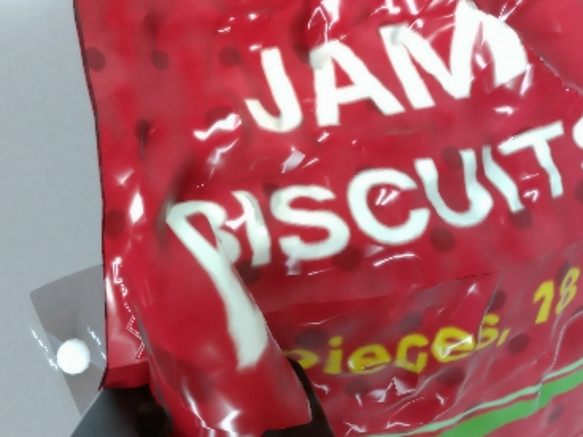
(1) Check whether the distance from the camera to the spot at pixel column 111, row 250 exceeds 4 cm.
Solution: Yes.
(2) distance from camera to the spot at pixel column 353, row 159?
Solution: Somewhere near 9.7 cm.
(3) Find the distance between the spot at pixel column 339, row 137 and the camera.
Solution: Roughly 9.7 cm from the viewpoint.
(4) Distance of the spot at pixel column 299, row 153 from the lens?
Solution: About 9.6 cm.
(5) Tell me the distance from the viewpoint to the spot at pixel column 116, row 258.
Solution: The spot at pixel column 116, row 258 sits about 8.6 cm away.
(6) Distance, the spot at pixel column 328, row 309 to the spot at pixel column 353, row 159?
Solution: Looks like 1.3 cm.
